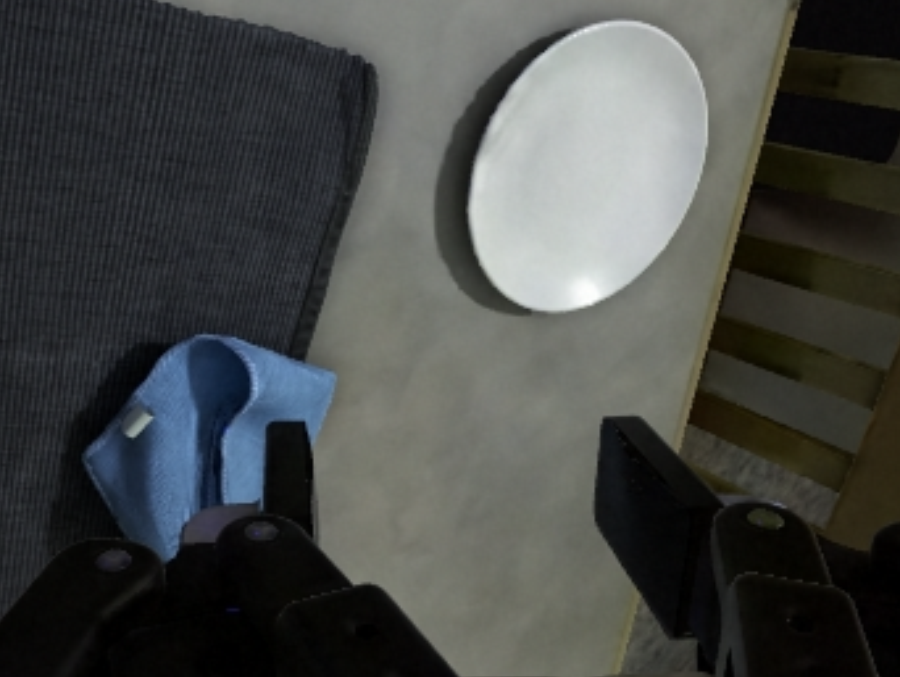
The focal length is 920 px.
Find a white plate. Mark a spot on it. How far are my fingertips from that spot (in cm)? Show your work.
Where the fingertips would meet: pixel (450, 457), depth ≈ 17.1 cm
White plate: pixel (635, 119), depth ≈ 44.3 cm
Forward = object depth - fingertip depth = 44.3 - 17.1 = 27.2 cm
Right of the fingertips ≈ 12.6 cm
Down from the fingertips ≈ -12.3 cm
Distance = √(forward² + right² + down²) = √(27.2² + 12.6² + (-12.3)²) = 32.4 cm
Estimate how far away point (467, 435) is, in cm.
48.8
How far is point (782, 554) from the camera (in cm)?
11.4
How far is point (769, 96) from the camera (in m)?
0.482
